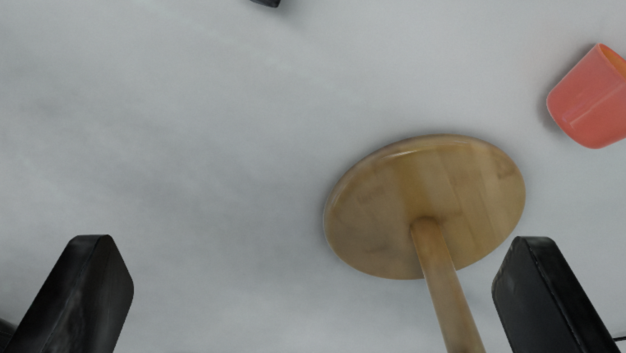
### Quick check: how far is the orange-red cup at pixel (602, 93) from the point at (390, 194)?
0.144 m

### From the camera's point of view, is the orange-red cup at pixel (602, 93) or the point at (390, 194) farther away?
the point at (390, 194)

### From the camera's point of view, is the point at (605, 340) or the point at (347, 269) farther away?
the point at (347, 269)

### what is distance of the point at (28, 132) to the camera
0.271 m

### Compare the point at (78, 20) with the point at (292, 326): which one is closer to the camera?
the point at (78, 20)

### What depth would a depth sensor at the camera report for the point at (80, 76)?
0.246 m

